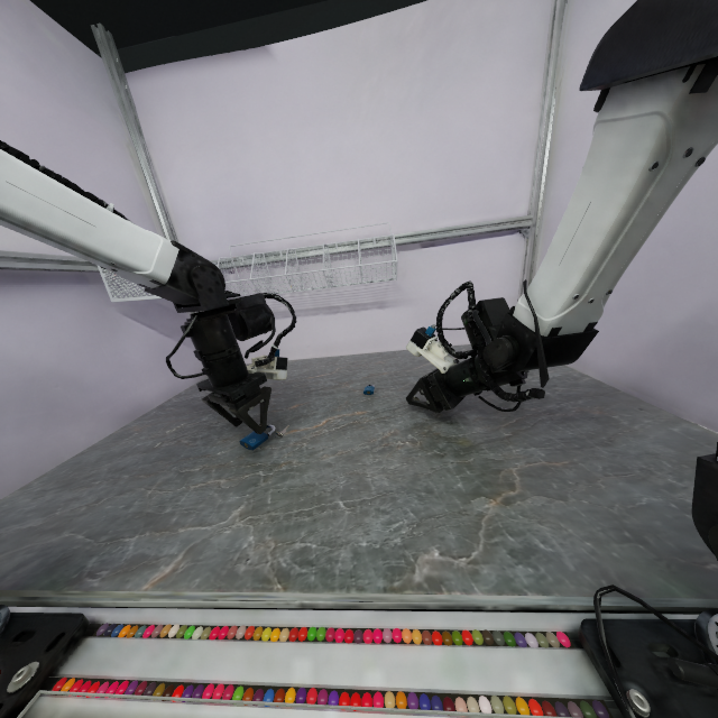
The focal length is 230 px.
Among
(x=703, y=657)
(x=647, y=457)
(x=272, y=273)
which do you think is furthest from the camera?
(x=272, y=273)

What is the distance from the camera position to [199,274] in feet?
0.970

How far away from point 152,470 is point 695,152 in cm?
70.4

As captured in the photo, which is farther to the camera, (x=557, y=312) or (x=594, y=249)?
(x=557, y=312)

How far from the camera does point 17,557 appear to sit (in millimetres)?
275

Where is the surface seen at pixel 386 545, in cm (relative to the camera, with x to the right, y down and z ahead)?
(2.9, 19.7, 24.0)

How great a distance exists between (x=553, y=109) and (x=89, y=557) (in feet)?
4.240

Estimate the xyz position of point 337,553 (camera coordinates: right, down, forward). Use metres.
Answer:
(-0.023, 0.204, 0.239)

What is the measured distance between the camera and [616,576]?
0.198 m

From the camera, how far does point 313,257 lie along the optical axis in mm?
796

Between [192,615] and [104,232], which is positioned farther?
[104,232]

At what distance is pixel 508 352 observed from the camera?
0.265 m

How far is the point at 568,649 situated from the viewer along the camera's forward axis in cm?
16.7

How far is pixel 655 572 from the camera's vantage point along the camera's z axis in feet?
0.647

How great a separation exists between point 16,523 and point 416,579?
1.805 feet

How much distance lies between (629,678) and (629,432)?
332 mm

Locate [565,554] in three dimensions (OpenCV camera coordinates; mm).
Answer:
(196, 186, 216)

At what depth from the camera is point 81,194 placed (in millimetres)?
229

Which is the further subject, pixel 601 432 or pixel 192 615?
pixel 601 432

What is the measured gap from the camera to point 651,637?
0.159m

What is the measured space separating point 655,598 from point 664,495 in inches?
5.33

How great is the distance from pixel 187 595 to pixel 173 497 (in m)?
0.152

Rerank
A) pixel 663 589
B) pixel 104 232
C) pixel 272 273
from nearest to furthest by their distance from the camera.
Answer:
pixel 663 589
pixel 104 232
pixel 272 273
